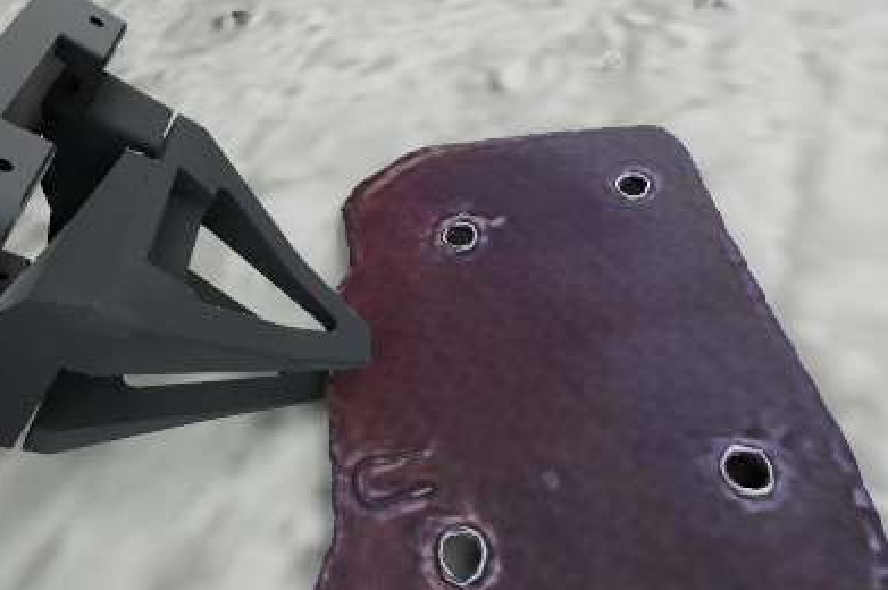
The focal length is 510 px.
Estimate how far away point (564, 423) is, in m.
0.155
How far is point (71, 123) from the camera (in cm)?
10.8
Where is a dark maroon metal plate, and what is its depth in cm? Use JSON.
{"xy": [582, 484], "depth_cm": 14.5}
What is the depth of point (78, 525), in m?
0.161
